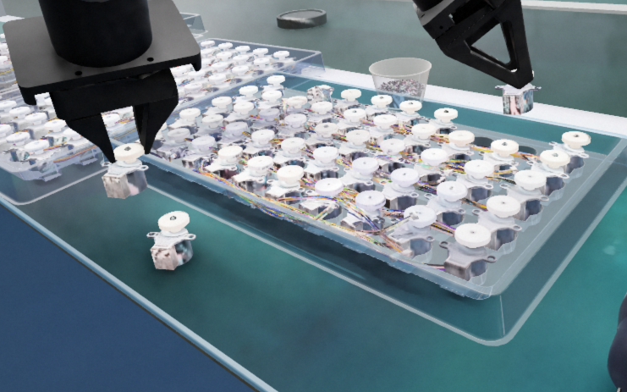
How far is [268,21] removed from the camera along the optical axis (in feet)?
3.87

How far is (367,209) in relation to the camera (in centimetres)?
38.2

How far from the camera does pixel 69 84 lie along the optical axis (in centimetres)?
30.5

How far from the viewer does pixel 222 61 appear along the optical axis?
80.1cm

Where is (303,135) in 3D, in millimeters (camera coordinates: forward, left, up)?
(540, 10, 61)

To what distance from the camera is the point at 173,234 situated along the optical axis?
0.40m

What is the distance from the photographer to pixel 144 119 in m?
0.37

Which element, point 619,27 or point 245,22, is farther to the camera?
point 245,22

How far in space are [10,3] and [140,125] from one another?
70.53 inches

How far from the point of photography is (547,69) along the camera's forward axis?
718 mm

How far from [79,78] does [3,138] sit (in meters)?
0.36

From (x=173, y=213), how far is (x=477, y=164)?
23.3 cm

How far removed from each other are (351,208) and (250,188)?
106 mm

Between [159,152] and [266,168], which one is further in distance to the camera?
[159,152]

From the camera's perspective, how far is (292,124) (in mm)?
536

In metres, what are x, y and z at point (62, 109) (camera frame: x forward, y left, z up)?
(0.314, 0.143, 0.049)

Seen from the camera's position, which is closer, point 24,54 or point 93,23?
point 93,23
